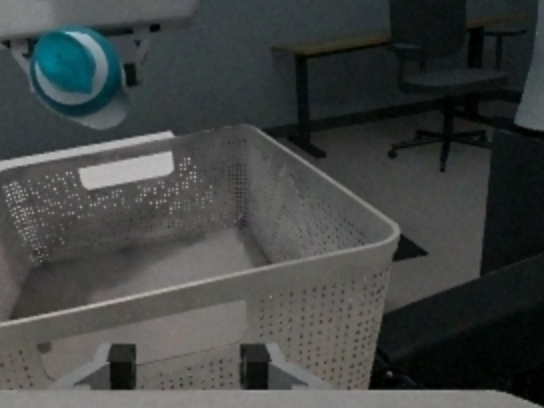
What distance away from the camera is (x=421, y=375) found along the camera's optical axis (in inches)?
27.84

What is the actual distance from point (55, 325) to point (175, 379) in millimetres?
73

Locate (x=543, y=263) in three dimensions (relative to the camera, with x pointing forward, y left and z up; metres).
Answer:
(0.830, -0.405, -0.090)

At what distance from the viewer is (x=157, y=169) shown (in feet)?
2.750

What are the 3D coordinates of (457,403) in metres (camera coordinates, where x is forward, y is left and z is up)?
(0.143, -0.048, -0.055)

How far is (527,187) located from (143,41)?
0.717 m

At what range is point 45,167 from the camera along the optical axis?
0.486 metres

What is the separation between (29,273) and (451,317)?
23.07 inches

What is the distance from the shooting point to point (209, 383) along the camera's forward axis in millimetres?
253

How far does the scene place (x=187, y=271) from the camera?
483 mm

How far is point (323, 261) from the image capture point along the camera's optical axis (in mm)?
244

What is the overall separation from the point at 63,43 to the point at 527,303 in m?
0.724

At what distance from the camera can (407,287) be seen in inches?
71.40

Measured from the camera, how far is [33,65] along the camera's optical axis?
0.289 m

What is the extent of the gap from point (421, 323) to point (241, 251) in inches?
13.44

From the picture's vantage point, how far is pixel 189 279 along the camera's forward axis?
0.468m

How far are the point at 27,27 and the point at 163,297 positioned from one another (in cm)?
26.1

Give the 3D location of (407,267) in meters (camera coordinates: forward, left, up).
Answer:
(1.940, -0.488, -0.240)
